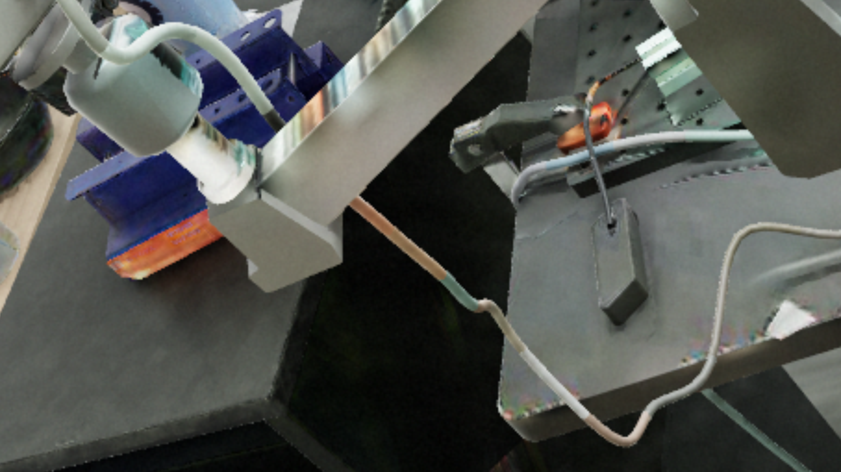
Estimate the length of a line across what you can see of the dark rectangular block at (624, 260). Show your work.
Real span ≈ 2.8 cm
Endpoints: (594, 264), (644, 259)
Apparent span = √((644 − 594)² + (264 − 259)²) = 50 px
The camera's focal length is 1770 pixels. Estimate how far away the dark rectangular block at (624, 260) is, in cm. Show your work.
Distance = focal length × real span / apparent span = 1770 × 2.8 / 50 = 99.1 cm
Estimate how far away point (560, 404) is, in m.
0.95
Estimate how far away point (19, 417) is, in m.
1.26
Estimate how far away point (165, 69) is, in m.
0.52
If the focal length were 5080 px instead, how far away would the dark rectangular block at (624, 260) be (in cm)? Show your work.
Distance = focal length × real span / apparent span = 5080 × 2.8 / 50 = 284.5 cm
